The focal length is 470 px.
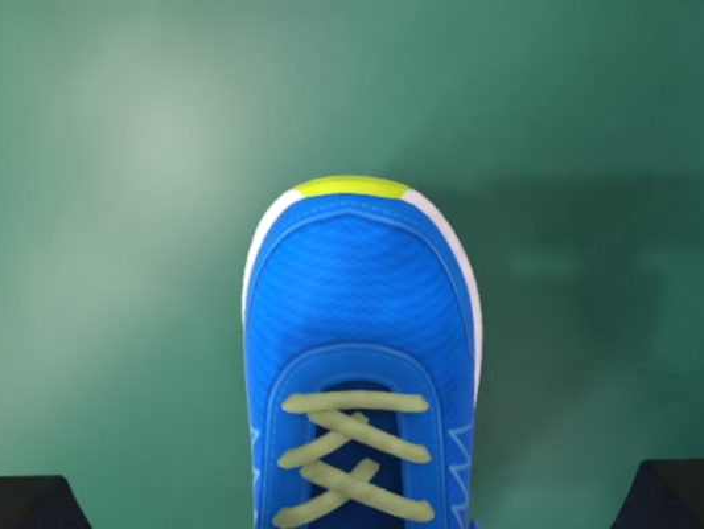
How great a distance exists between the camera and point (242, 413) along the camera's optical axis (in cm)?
22.5

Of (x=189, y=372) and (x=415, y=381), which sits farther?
(x=189, y=372)

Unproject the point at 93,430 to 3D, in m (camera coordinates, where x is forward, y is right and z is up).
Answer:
(0.229, -0.122, -0.079)

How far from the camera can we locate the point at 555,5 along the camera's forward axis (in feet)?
0.588

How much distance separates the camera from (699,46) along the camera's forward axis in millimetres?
182

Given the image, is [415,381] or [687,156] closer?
[415,381]

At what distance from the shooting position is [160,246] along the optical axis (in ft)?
0.676

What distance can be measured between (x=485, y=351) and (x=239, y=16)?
174 millimetres

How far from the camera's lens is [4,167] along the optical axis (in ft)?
0.654

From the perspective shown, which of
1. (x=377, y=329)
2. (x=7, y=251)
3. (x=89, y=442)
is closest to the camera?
(x=377, y=329)

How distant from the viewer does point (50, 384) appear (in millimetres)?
223

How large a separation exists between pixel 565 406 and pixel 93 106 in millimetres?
246

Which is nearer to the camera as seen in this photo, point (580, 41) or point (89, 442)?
point (580, 41)

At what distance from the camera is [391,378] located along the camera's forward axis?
0.384ft

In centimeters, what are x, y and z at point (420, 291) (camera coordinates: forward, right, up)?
(11.7, 1.7, -0.7)

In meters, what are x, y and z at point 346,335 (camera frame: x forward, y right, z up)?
(0.115, -0.001, -0.017)

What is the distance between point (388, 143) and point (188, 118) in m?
0.082

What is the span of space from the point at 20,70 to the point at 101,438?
0.537ft

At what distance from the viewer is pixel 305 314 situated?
115mm

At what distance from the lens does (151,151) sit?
196 mm

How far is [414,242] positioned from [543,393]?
0.473ft

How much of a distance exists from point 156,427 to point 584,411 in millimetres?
205

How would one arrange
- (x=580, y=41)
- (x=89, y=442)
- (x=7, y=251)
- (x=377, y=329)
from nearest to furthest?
1. (x=377, y=329)
2. (x=580, y=41)
3. (x=7, y=251)
4. (x=89, y=442)
